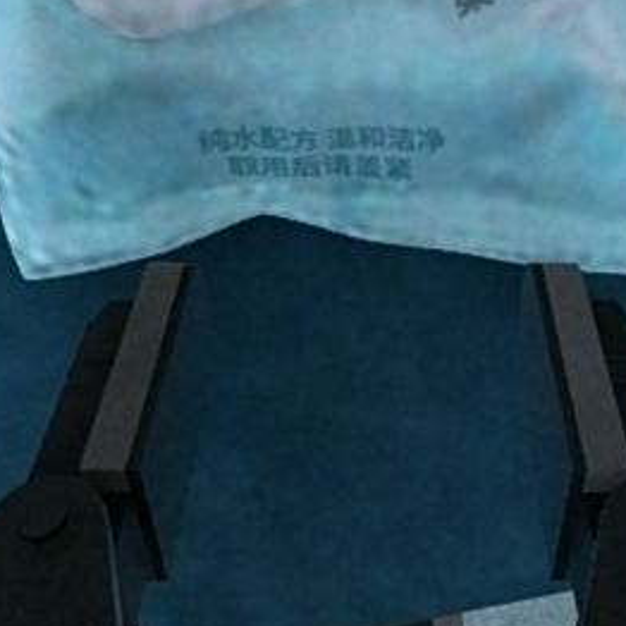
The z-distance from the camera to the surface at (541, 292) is 12.2cm.
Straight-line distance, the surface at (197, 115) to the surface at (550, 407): 6.3cm.
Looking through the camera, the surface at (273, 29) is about 12.3cm away.
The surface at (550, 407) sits 11.3cm from the camera.
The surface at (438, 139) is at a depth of 13.3cm.
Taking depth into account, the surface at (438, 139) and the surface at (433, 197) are 1.2cm apart.
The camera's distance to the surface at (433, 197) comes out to 14.3cm.
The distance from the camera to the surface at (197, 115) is 13.3cm.
